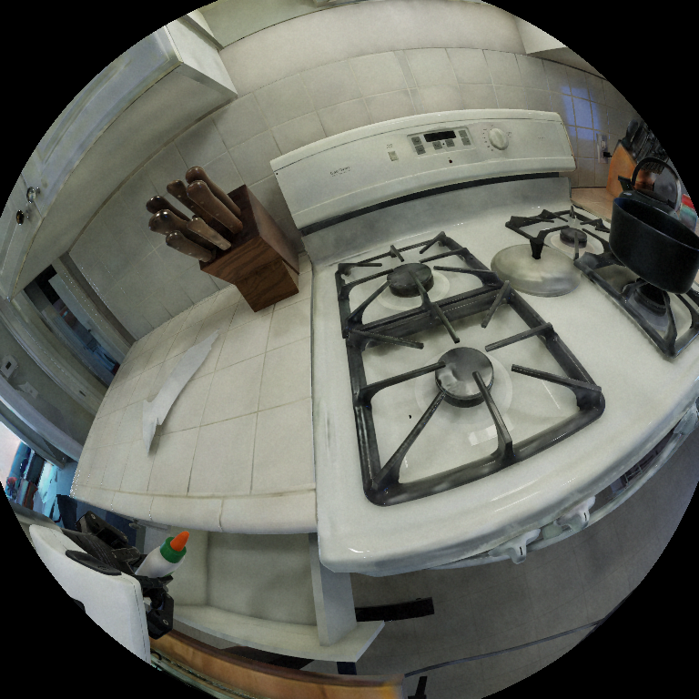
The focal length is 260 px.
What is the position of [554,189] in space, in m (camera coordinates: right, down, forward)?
(0.551, -0.429, 0.438)

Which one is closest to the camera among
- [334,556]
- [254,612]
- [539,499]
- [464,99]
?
[539,499]

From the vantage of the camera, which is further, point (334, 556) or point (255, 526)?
point (255, 526)

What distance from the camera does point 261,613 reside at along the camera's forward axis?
0.245 m

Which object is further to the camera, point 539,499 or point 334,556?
point 334,556

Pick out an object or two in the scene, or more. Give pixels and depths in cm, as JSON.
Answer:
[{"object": "metal pot lid", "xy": [541, 271], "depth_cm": 29.8}, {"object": "white glue bottle", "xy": [155, 564], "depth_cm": 13.8}, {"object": "burner grate", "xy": [377, 484], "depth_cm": 19.0}, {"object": "black saucepan", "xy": [620, 242], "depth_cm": 20.6}]

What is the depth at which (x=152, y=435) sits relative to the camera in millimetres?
312

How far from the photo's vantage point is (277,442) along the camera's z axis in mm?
272

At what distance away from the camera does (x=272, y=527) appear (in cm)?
20.3

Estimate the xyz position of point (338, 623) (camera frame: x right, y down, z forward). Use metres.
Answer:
(-0.014, 0.340, 0.187)

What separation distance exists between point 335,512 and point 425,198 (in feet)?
1.905

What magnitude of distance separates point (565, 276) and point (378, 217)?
0.387 metres

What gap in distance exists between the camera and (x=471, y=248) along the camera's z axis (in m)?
0.431

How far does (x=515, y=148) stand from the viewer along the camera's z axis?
1.192 ft

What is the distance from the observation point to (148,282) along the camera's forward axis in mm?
612

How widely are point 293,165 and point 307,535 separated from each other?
66.6 centimetres

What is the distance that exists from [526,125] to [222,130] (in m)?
0.702

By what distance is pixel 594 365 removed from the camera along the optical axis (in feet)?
0.642
